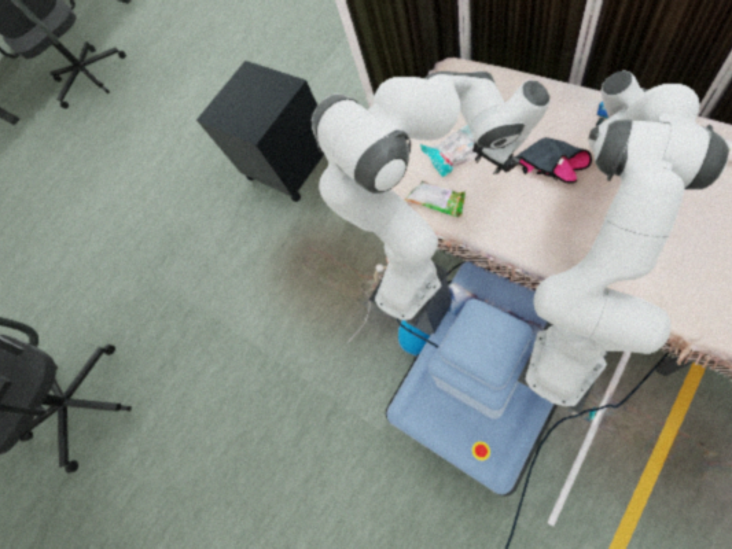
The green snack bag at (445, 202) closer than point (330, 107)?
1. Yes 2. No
2. No
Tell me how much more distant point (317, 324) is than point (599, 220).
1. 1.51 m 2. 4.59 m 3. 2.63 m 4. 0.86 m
4. 0.86 m
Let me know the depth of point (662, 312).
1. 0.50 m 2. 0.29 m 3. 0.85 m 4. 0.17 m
3. 0.85 m
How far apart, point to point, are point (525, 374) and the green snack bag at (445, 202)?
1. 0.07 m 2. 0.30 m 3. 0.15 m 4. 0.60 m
4. 0.60 m
